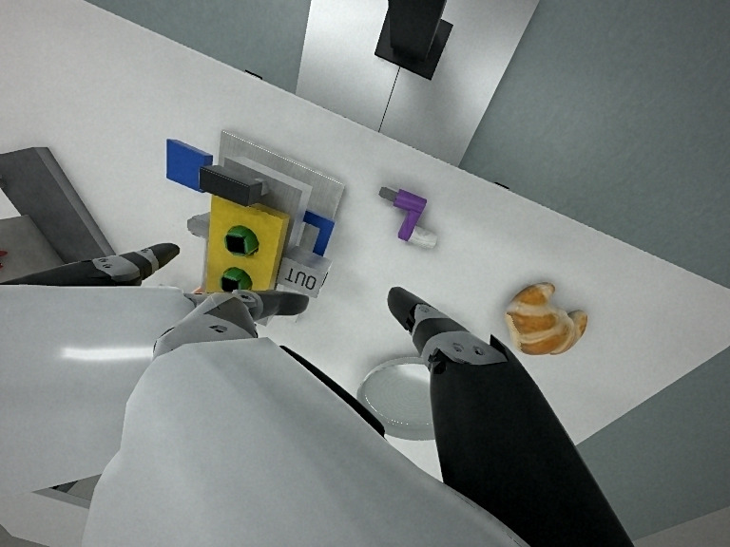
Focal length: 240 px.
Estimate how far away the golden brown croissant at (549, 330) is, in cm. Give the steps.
True size ≈ 9.3 cm
Endpoints: (513, 298), (570, 348)
Size in the image = √((570 − 513)² + (348 − 298)²) = 76 px
Depth = focal length × true size ÷ size in the image = 240 × 9.3 ÷ 76 = 29.4 cm
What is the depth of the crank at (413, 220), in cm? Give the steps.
True size ≈ 7.2 cm
Endpoints: (399, 189), (425, 247)
Size in the image = √((425 − 399)² + (247 − 189)²) = 64 px
Depth = focal length × true size ÷ size in the image = 240 × 7.2 ÷ 64 = 27.0 cm
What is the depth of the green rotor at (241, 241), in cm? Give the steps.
True size ≈ 2.4 cm
Endpoints: (231, 253), (252, 231)
Size in the image = √((252 − 231)² + (253 − 231)²) = 30 px
Depth = focal length × true size ÷ size in the image = 240 × 2.4 ÷ 30 = 19.2 cm
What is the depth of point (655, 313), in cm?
30.3
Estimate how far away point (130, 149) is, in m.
0.284
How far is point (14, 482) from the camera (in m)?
0.085
